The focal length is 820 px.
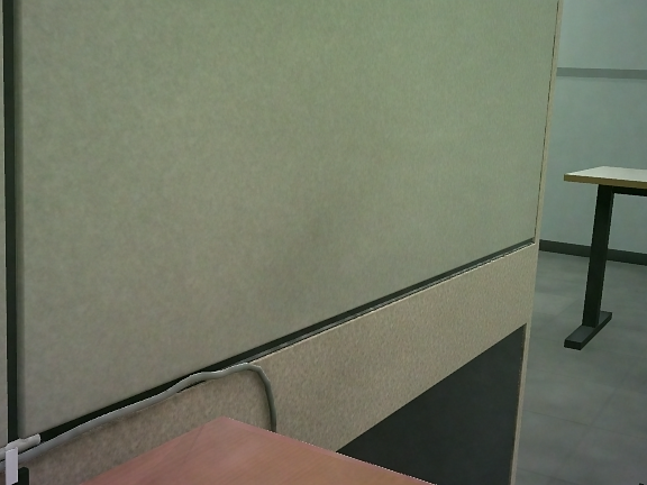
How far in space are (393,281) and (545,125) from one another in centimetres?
52.5

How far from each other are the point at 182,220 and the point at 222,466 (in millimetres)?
164

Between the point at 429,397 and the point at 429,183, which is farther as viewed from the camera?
the point at 429,397

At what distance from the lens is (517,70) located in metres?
1.101

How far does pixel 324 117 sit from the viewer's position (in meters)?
0.687

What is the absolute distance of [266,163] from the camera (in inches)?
24.53

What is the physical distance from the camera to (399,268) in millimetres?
859

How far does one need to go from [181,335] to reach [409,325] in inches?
15.22

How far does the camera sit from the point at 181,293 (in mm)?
556

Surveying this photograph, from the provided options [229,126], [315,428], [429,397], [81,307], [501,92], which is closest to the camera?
[81,307]

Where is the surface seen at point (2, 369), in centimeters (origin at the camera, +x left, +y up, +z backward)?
(17.3, -6.9, -43.6)

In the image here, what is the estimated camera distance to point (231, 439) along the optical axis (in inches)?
22.55

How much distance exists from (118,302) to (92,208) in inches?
2.55

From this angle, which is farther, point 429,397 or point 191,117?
point 429,397

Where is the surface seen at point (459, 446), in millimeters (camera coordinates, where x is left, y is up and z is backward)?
(-186, -277, -1113)

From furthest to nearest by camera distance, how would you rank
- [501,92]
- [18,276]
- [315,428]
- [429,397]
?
[501,92]
[429,397]
[315,428]
[18,276]

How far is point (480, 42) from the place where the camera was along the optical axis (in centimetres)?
97.1

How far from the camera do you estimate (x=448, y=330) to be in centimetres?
100.2

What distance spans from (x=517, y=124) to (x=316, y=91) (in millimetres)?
537

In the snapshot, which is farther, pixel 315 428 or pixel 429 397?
pixel 429 397

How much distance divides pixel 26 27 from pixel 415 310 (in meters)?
0.579

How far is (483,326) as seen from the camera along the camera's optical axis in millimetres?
1115

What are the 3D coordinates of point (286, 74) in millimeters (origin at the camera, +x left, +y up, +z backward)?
(28, 130, -631)
